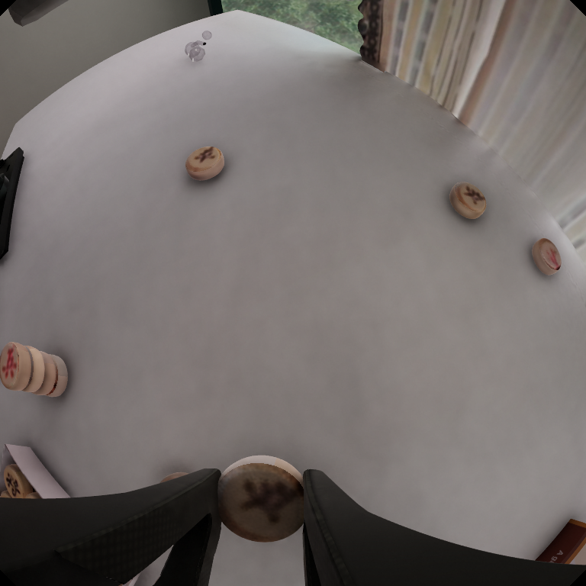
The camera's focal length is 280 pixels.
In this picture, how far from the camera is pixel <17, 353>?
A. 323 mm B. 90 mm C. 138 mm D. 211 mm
B
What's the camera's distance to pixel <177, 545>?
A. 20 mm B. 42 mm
B
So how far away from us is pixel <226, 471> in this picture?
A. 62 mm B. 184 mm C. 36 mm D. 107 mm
A
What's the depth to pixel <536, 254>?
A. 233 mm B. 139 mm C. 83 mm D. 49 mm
B
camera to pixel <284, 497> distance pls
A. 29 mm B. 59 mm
B
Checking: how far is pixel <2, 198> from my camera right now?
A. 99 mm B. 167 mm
B
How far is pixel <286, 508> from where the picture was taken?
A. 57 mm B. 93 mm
A
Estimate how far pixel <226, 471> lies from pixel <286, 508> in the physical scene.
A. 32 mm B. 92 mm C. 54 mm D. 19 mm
D
